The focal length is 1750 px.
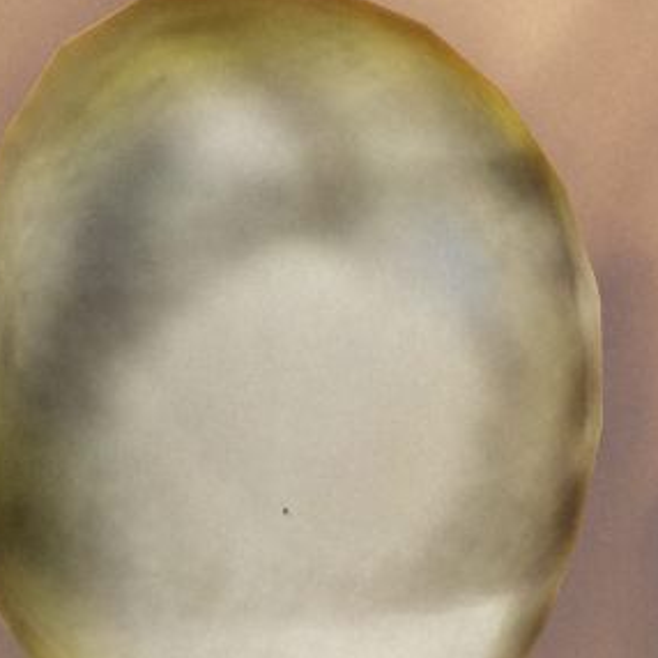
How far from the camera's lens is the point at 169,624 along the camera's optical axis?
0.296ft

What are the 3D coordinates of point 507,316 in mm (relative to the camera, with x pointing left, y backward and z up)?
(-9, -89, 1)

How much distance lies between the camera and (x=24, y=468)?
0.287 feet

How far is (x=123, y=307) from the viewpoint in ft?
0.276

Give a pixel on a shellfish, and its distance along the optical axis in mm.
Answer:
[288,362], 86 mm

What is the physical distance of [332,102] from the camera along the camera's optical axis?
0.084m

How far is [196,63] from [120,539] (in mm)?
24

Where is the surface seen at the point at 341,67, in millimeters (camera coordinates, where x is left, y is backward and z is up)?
(-1, -84, 13)

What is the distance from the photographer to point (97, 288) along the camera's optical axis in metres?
0.084

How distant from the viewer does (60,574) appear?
8.9 cm

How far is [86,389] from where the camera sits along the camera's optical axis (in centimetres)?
8.5

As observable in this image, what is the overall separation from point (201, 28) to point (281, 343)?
16 millimetres

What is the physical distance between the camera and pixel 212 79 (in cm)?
8.3

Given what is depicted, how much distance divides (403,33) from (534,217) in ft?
0.038
